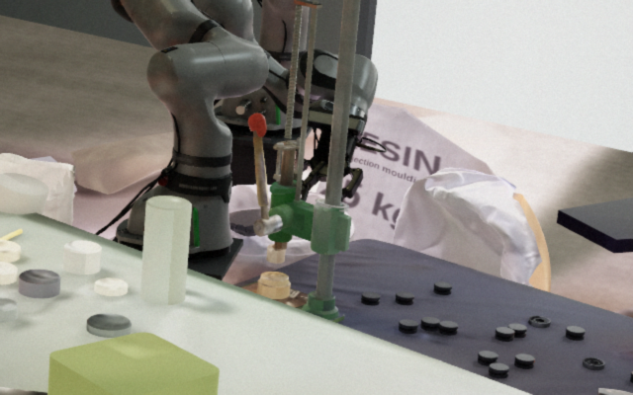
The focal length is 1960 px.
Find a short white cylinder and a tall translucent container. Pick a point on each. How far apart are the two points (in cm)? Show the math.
Short white cylinder: at (79, 257), depth ≈ 305.9 cm
Tall translucent container: at (157, 261), depth ≈ 295.4 cm
Difference in the image plane ≈ 13.1 cm
Depth difference = 305.9 - 295.4 = 10.5 cm
Distance = √(difference in the image plane² + depth difference²) = √(13.1² + 10.5²) = 16.8 cm
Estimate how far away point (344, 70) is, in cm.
334.5
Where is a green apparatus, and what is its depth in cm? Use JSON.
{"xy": [326, 220], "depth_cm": 340.9}
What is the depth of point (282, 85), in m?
4.057
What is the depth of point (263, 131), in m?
3.387
